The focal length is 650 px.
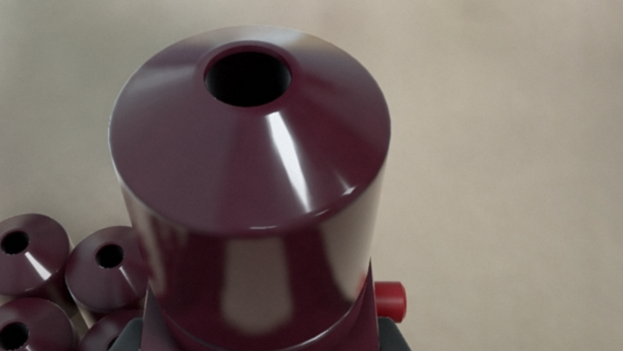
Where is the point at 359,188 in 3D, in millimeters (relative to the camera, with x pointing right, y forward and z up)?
(5, 62, -1)

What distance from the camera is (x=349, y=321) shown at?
0.285ft

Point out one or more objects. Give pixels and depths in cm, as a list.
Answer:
- dark red cylinder [267, 200]: 5.9 cm

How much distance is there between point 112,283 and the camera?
18.8 centimetres

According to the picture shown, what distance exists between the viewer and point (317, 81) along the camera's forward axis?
2.54 inches

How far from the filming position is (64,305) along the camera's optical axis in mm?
205

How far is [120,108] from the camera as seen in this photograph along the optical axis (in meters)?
0.067

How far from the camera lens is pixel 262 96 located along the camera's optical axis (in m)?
0.071

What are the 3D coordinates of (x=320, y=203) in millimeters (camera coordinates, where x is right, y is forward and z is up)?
(1, 61, -3)

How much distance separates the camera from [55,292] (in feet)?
0.649

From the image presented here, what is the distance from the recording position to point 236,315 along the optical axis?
2.81 inches

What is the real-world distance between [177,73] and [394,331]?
1.99 inches

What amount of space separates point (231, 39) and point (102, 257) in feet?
0.477

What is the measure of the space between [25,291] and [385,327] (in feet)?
0.444

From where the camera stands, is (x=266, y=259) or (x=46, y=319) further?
(x=46, y=319)

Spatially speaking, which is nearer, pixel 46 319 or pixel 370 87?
pixel 370 87

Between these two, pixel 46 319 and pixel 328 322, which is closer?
pixel 328 322
